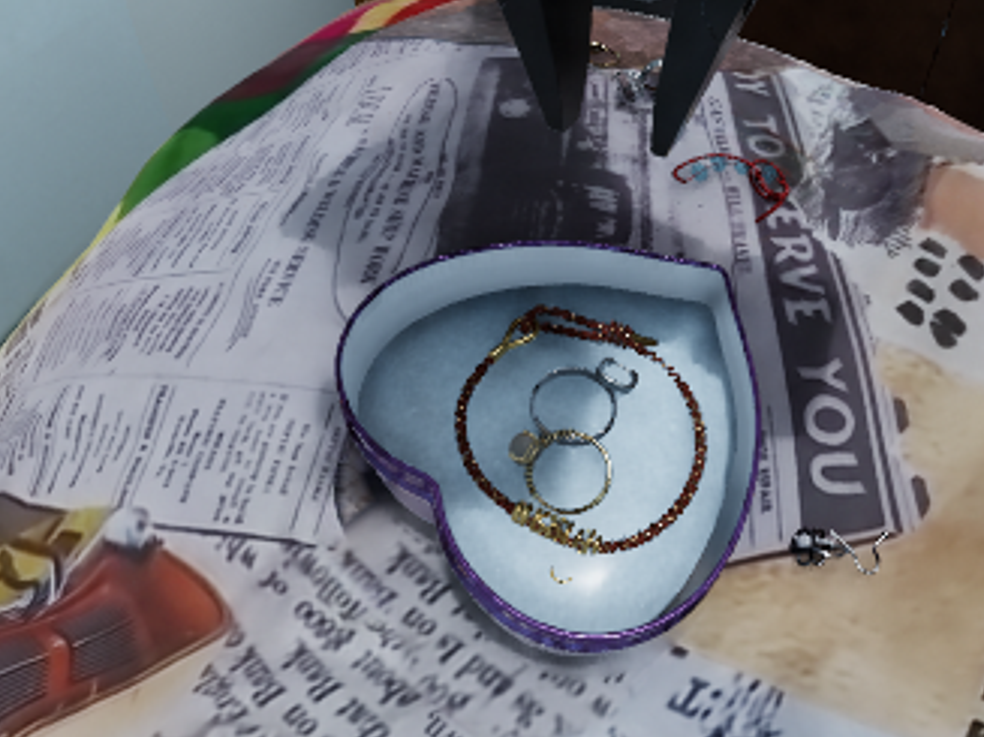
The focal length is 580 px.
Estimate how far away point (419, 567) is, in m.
0.142
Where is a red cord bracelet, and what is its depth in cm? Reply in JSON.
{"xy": [717, 163], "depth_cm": 20.5}
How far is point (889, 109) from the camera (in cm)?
21.4
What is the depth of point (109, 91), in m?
0.854
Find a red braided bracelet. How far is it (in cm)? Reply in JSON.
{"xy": [555, 533], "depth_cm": 12.4}
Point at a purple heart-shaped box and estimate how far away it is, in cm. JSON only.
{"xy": [507, 269], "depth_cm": 16.1}
